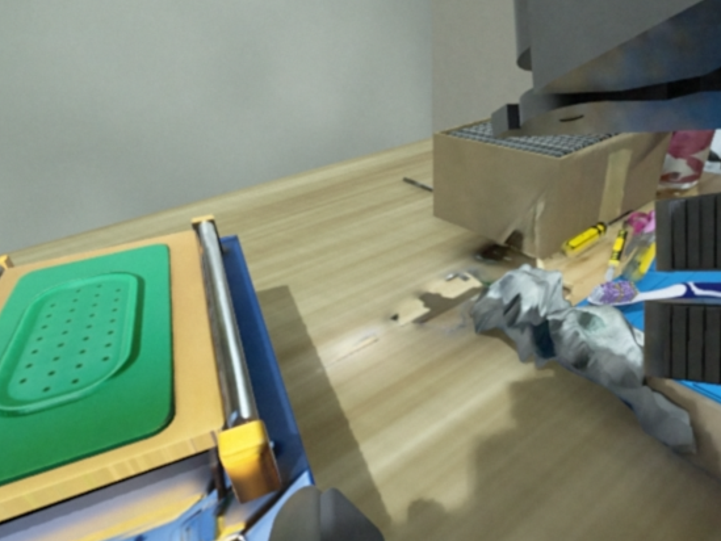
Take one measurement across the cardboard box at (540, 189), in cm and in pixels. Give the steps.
Real size ≈ 27.9 cm
Endpoints: (433, 181), (652, 199)
Size in the image = √((652 − 433)² + (199 − 181)²) = 220 px
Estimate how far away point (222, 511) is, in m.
0.157
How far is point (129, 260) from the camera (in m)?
0.266
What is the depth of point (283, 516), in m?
0.098
